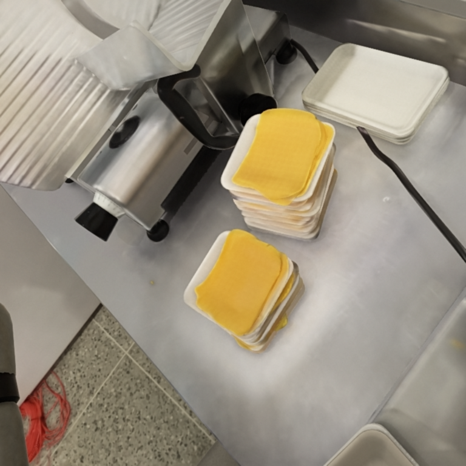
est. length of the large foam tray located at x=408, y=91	20 centimetres
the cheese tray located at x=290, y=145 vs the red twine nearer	The cheese tray
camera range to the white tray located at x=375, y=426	41 centimetres
